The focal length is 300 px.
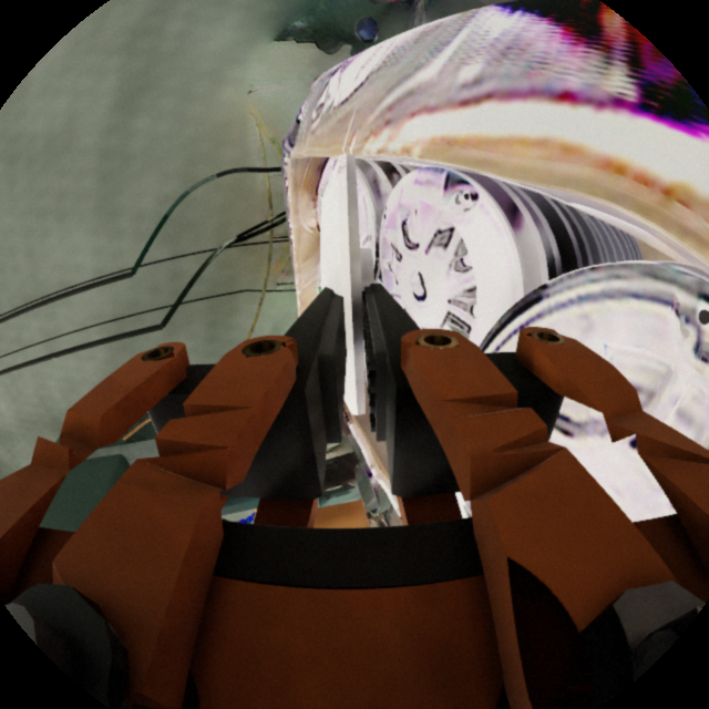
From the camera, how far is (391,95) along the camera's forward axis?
0.346 feet

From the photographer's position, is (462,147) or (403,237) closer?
(462,147)

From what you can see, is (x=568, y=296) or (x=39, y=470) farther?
(x=568, y=296)

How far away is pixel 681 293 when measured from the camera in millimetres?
38

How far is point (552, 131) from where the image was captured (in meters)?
0.047

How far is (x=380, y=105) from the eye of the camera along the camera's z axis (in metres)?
0.114

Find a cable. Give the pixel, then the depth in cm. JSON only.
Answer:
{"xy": [152, 239], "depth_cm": 39.9}

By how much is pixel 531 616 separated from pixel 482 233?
0.453 ft

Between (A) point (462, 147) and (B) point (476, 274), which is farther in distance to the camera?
(B) point (476, 274)

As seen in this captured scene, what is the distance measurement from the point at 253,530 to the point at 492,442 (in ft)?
0.065

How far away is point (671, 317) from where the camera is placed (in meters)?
0.040

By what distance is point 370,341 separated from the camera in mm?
61

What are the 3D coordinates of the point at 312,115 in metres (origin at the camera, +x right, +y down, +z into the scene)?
(-0.039, -0.222, 0.212)

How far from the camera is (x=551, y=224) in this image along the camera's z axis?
0.448 ft

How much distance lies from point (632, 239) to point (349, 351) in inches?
12.24

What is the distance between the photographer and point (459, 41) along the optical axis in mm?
70

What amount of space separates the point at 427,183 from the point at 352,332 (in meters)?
0.105

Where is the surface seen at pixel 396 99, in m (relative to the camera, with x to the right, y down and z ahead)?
(0.020, -0.120, 0.103)
